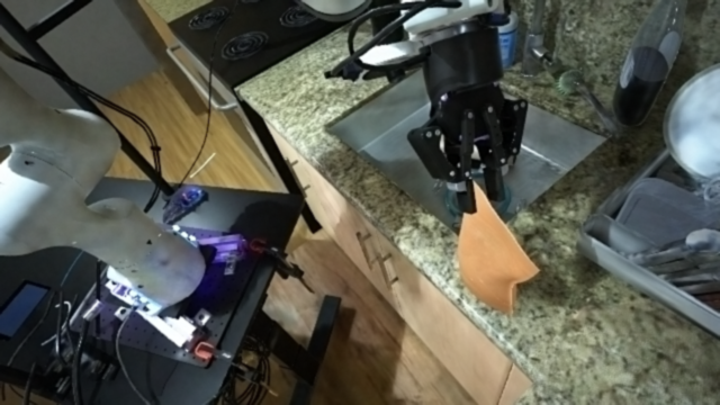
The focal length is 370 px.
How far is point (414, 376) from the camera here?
1342 millimetres

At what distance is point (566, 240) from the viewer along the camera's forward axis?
2.082ft

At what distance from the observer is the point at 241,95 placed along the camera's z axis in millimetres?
1173

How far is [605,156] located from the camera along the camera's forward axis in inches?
28.45

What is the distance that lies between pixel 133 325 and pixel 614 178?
1.05m

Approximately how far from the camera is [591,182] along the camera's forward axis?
694 mm

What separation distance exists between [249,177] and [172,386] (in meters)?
1.57

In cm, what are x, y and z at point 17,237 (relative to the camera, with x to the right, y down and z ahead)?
(-46.4, 4.8, 50.3)

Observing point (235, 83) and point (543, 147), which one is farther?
point (235, 83)

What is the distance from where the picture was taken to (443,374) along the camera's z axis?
4.351 feet

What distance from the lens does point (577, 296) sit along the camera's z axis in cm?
57.4

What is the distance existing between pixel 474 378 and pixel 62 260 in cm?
117.2

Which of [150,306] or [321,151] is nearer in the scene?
[150,306]

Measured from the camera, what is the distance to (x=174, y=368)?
76.6cm

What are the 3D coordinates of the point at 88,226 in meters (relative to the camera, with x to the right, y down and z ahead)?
(-0.429, 0.038, 0.587)

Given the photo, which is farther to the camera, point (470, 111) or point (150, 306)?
point (150, 306)

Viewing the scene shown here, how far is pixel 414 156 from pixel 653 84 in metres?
0.54

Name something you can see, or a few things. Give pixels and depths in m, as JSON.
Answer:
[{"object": "dish brush", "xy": [577, 80], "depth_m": 0.801}, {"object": "bottle", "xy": [650, 46], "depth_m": 0.634}, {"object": "spoon", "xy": [700, 243], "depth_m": 0.431}, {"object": "grey tub", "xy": [648, 217], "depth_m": 0.500}, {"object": "orange curved sheet", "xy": [486, 263], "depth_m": 0.516}, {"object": "water faucet", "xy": [528, 69], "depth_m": 0.901}]
